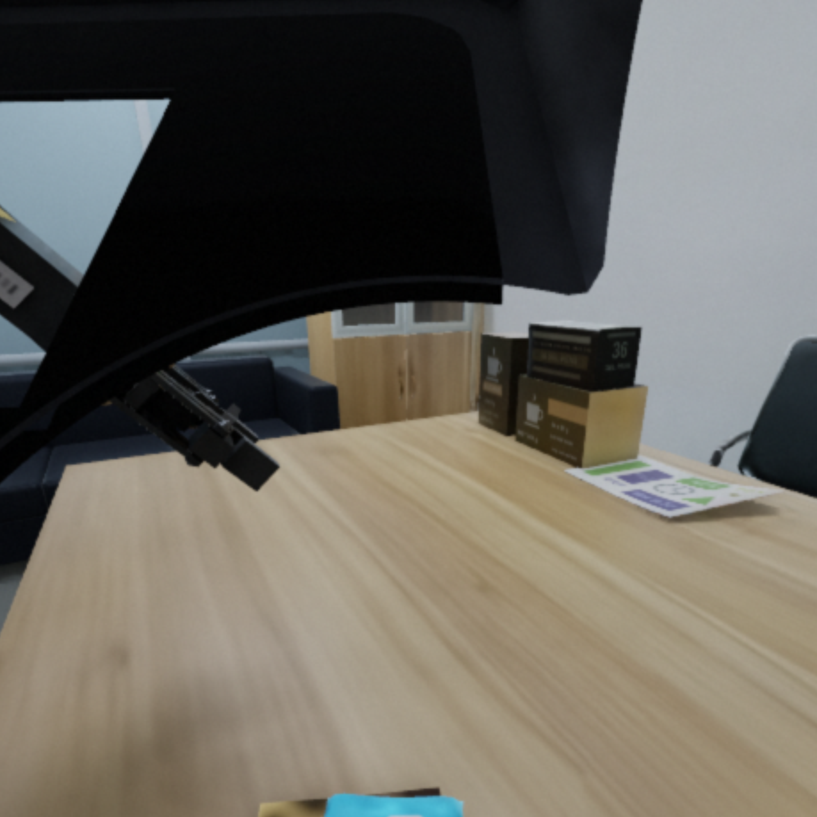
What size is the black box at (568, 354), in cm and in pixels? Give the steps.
Real size ~ 14.3 cm
Opposite edges: (528, 351), (637, 360)
Size in pixels = sqrt((637 - 528)**2 + (360 - 351)**2) = 109 px
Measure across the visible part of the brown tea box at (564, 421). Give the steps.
Real size ~ 17.5 cm
Opposite edges: (516, 418), (642, 428)
Size in pixels = sqrt((642 - 516)**2 + (428 - 418)**2) = 126 px
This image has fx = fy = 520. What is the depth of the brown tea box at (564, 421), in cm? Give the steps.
Depth = focal length * real size / size in pixels = 520 * 17.5 / 126 = 72.2 cm
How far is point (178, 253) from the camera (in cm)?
1.7
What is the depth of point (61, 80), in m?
0.023
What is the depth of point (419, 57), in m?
0.024
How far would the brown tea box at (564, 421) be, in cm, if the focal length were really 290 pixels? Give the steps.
Depth = focal length * real size / size in pixels = 290 * 17.5 / 126 = 40.3 cm
